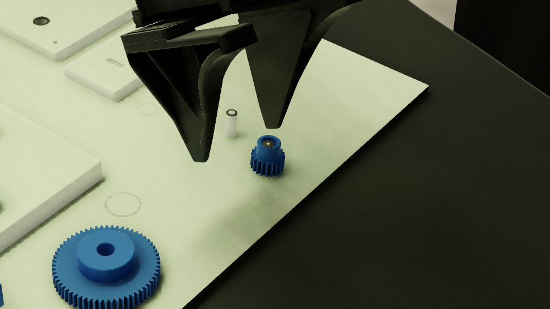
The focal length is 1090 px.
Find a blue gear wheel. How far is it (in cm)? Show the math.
Location: (106, 255)
Edge pixels: (51, 267), (160, 267)
Size in the image = 160 - 51 = 109 px
Real size: about 6.2 cm
Depth = focal length * real size / size in the image = 1090 * 6.2 / 109 = 62.0 cm
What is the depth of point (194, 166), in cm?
71.9
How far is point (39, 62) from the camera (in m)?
0.806
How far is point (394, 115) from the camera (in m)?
0.775
